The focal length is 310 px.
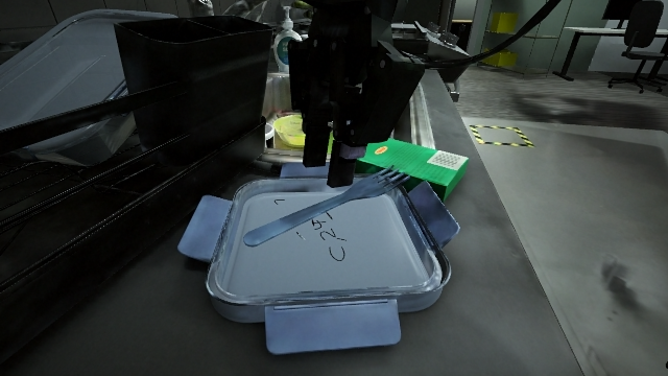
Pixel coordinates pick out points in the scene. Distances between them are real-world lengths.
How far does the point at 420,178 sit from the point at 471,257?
3.85 inches

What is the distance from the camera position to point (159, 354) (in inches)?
7.20

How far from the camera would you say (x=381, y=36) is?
194 millimetres

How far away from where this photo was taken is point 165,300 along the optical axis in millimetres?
216

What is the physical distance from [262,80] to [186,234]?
191 mm

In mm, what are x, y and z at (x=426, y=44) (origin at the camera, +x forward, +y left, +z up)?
(954, -281, 436)

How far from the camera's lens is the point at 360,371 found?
176 millimetres

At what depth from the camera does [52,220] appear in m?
0.270

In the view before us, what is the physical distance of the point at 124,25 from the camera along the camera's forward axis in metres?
0.232

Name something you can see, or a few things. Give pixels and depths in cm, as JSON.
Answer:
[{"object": "blue fork", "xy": [376, 190], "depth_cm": 30.7}]

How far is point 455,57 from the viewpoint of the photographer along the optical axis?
0.958m

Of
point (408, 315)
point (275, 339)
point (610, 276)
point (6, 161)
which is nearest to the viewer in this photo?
point (275, 339)

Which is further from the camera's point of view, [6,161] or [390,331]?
[6,161]

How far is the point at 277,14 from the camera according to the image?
4.129 ft

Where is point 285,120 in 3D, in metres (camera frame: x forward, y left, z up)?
(0.824, 0.127, 0.177)

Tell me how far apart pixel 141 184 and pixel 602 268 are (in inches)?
73.30

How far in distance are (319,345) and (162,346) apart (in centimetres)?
9.5
